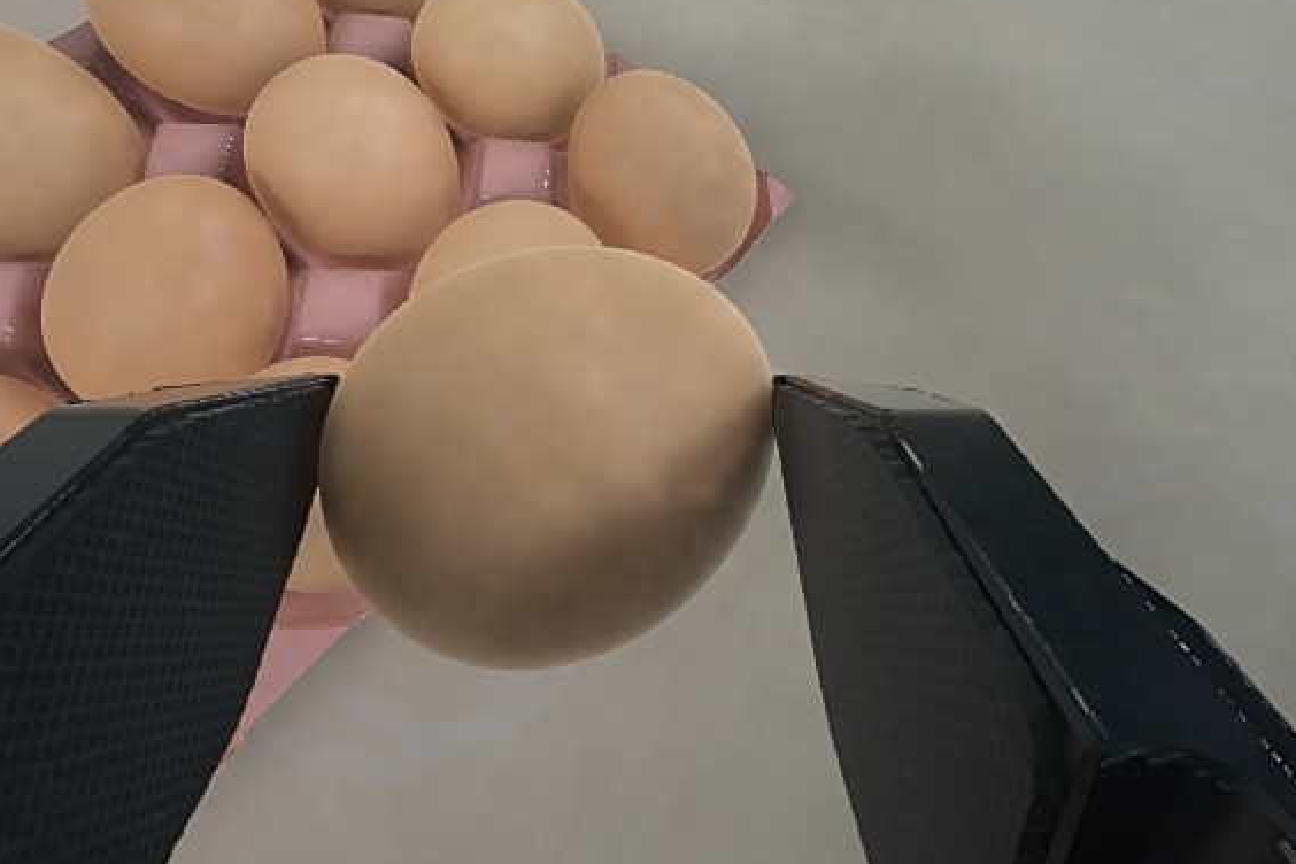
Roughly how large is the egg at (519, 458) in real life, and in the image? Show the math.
Actual size ≈ 4.2 cm
Endpoints: (319, 458), (772, 458)
Size in the image = 772 - 319 = 453 px
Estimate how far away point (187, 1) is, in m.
0.158
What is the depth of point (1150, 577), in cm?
19.7
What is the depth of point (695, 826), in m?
0.168
